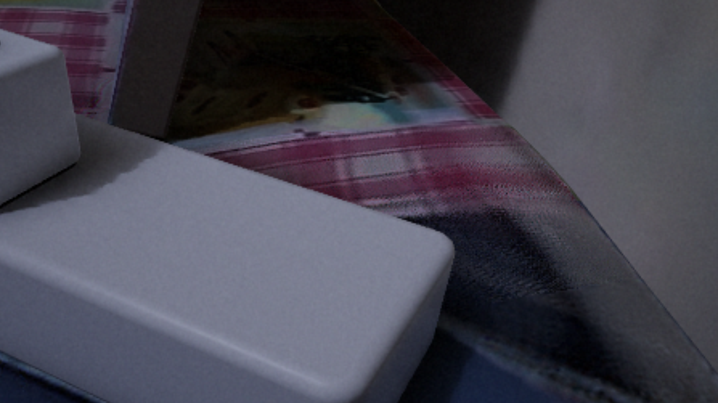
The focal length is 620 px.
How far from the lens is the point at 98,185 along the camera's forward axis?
0.406ft

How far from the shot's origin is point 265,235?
0.117 meters

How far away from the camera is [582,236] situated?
16.7 cm

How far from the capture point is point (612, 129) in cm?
21.1

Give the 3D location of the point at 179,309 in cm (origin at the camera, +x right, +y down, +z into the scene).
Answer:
(-2.9, 1.7, 9.9)

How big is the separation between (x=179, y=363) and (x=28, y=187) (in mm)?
48

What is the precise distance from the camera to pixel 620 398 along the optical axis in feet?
0.413

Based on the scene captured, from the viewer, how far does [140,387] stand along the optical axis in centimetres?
10.9

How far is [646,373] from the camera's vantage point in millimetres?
132

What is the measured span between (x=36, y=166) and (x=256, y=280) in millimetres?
49

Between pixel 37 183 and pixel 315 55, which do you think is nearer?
pixel 37 183

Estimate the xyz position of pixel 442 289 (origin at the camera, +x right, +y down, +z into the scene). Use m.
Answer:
(0.017, 0.018, 0.122)

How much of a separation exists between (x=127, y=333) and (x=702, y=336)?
16.0cm

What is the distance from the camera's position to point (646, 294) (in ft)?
0.501

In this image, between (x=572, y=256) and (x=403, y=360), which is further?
(x=572, y=256)

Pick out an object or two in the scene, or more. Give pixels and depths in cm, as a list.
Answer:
- dark grey panel (146,108): 19.3 cm
- white power strip (119,293): 10.1 cm

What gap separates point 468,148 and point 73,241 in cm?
12.4

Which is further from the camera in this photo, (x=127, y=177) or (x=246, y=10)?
(x=246, y=10)
